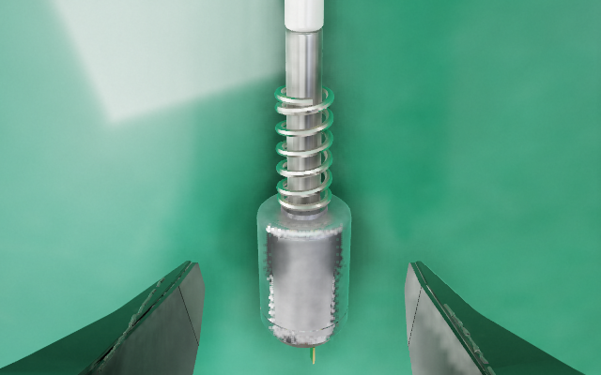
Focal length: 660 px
**Question:** The surface at (36, 347) vs the grey metal cylinder at pixel (300, 241): how much deeper into the scene is the first? Report lengths in centimeters. Roughly is fine. Format: JSON
**Answer:** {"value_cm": 5}

**Question:** The surface at (549, 207) vs the surface at (183, 289): how much deeper into the scene is the first? Report lengths in centimeters. Roughly is fine. Format: JSON
**Answer:** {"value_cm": 2}

**Question:** 40 cm — is the surface at (537, 303) closer than that to the camera? Format: JSON
**Answer:** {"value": true}

